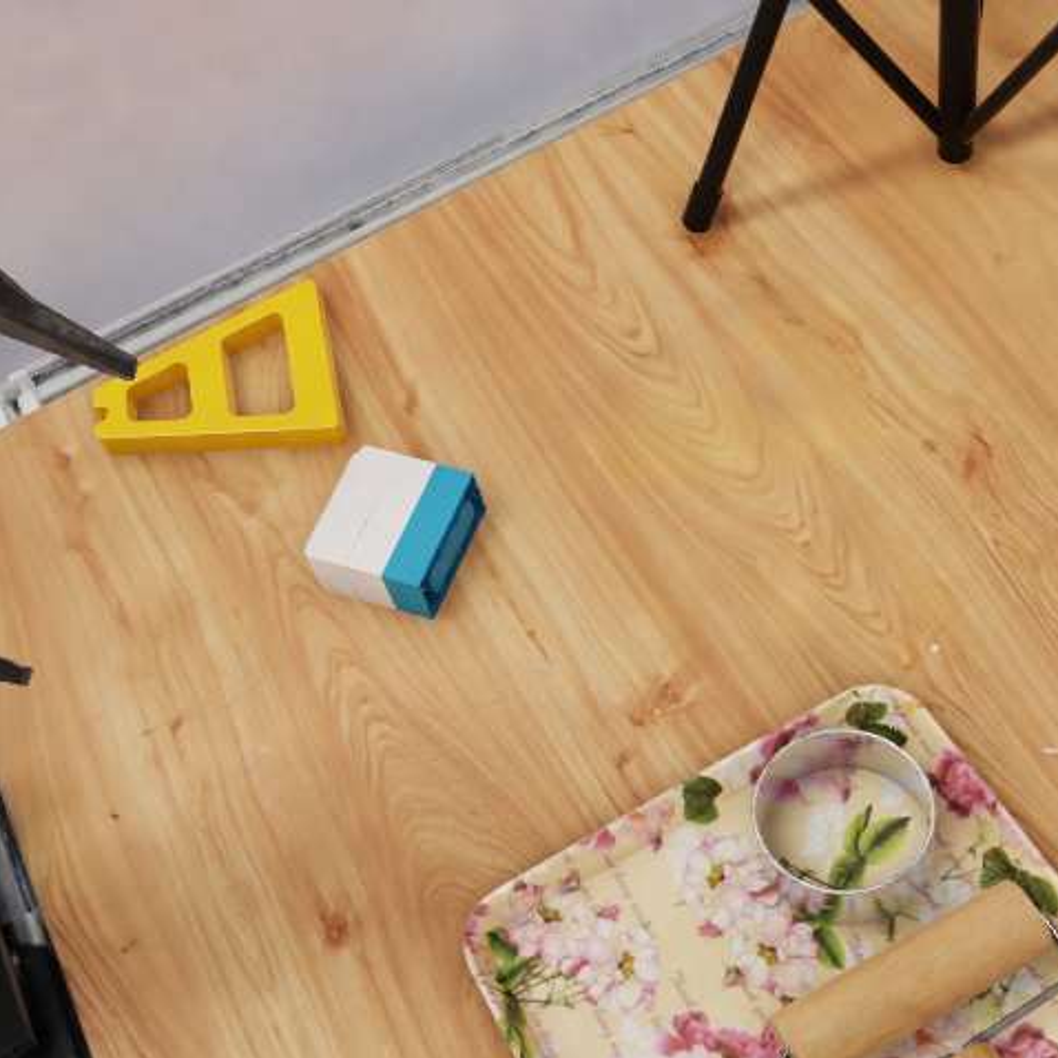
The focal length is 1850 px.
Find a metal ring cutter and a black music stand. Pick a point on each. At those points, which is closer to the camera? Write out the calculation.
Metal ring cutter: at (851, 753), depth ≈ 75.1 cm
Black music stand: at (961, 27), depth ≈ 83.8 cm
Comparison: 75.1 < 83.8
Closer to the camera: metal ring cutter
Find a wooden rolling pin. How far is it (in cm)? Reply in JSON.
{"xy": [859, 1001], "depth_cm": 68.3}
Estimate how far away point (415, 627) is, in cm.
85.6
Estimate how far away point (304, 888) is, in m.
0.80
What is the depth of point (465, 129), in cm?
106.2
